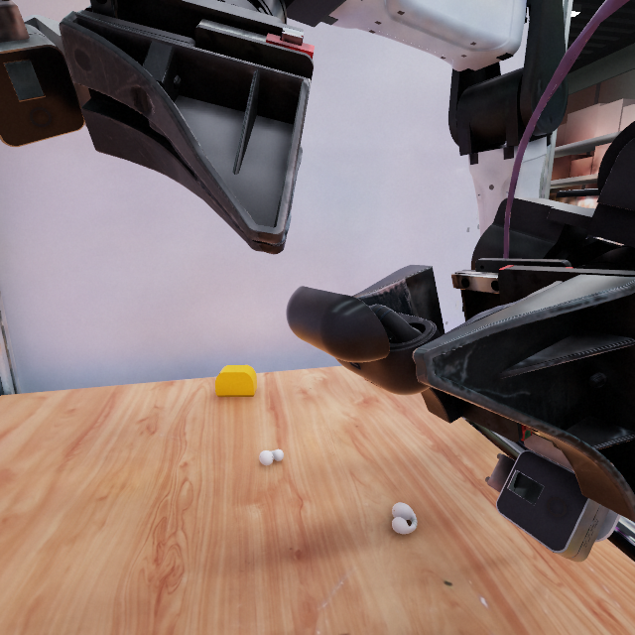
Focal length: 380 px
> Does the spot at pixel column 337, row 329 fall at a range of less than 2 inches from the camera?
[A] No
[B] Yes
A
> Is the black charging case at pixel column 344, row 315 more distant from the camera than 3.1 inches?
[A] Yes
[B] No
A
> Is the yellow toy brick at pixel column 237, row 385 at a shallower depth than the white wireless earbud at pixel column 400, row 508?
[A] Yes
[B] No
B
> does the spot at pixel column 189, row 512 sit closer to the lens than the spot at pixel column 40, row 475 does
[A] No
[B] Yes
B
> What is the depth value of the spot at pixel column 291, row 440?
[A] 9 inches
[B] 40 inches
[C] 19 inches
C
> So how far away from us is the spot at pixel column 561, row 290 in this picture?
5 inches
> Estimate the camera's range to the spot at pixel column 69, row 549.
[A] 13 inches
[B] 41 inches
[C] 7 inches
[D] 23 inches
A
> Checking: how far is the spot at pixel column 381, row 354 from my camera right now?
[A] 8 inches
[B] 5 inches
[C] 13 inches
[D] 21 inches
B
